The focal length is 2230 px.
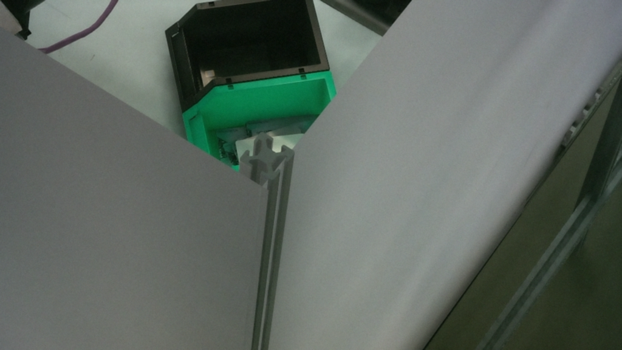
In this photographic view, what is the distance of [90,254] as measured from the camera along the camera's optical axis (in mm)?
1886

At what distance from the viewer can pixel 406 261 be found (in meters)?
2.275

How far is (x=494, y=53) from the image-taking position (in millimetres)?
2092

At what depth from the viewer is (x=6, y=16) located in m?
2.576

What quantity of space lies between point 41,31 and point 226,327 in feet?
3.348

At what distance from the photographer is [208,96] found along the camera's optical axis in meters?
2.659

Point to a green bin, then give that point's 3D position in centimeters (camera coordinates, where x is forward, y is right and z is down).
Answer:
(222, 112), at (268.6, -10.6, -7.5)

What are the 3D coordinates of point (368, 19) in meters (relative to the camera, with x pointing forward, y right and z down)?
(2.811, 0.072, -0.196)

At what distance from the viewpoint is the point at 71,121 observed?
171.2 centimetres

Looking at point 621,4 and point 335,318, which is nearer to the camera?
point 335,318

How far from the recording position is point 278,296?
1.850 m

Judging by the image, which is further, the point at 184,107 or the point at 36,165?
the point at 184,107

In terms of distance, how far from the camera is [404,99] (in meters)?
1.865

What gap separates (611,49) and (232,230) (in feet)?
3.675

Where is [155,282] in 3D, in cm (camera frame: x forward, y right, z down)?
(184.9, -12.9, 8.9)

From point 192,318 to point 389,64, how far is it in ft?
0.930

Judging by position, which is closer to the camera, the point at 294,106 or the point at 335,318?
the point at 335,318

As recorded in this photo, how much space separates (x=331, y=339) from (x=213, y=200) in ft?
1.655

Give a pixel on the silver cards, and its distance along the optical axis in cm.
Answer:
(234,134), 270.8 cm
